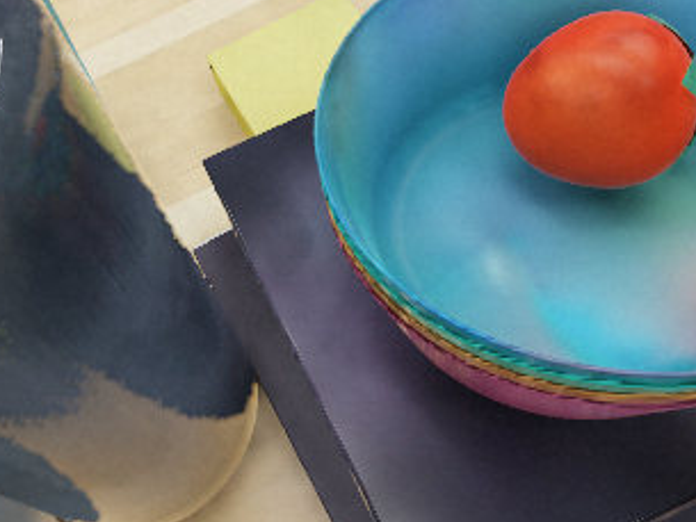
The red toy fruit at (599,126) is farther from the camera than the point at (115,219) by 36 mm.
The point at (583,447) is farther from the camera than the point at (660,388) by 55 mm.
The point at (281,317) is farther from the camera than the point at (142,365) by 55 mm.
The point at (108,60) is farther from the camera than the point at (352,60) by 183 mm.
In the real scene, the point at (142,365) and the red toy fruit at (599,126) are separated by 119 mm, point to point.
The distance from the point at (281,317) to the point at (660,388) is 109 mm.
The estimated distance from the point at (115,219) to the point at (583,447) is 129 mm.
